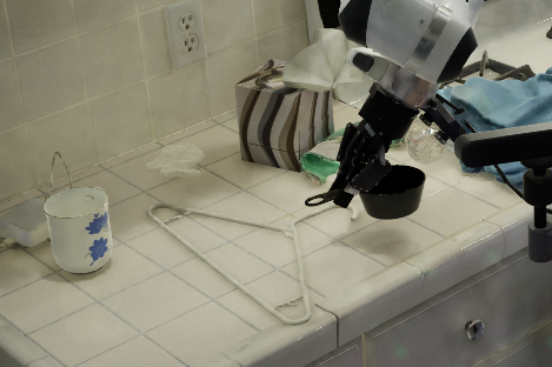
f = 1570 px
- Of the white mug and the crumpled translucent sheet at <178, 154>, which sits deeper in the scene?
- the crumpled translucent sheet
- Does the white mug stretch wider than 0.2 meters?
- no
- Distance from the striped box at <261, 95> to the crumpled translucent sheet at <178, 154>?
- about 0.2 meters
